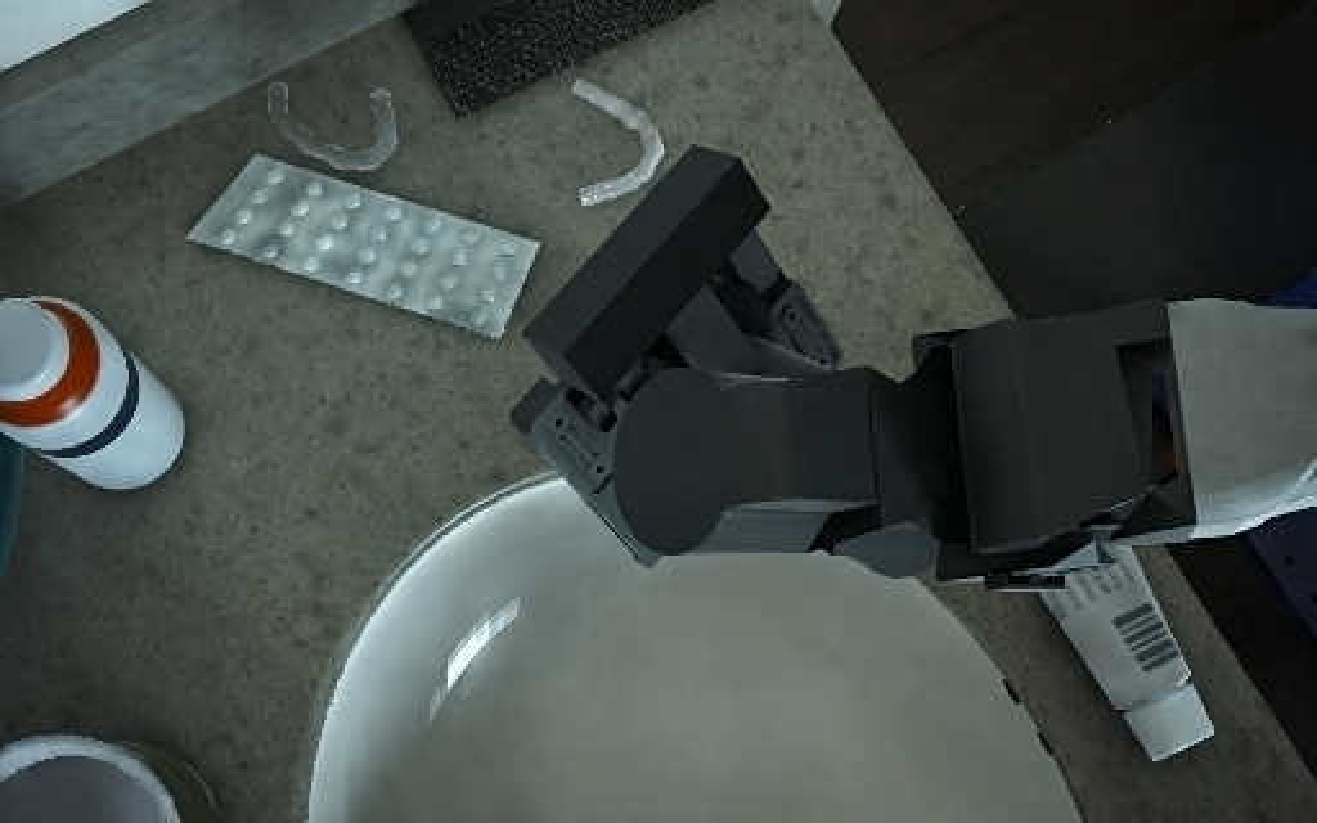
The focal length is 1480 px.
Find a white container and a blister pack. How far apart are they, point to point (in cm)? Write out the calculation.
White container: at (129, 435), depth ≈ 59.6 cm
Blister pack: at (381, 266), depth ≈ 69.5 cm
Gap across the image ≈ 11.4 cm
Depth gap = 69.5 - 59.6 = 9.9 cm
Distance = √(gap across the image² + depth gap²) = √(11.4² + 9.9²) = 15.1 cm
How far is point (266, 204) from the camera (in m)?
0.695
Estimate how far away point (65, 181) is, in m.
0.691
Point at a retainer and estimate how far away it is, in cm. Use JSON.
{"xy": [654, 153], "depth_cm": 71.3}
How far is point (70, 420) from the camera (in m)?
0.540
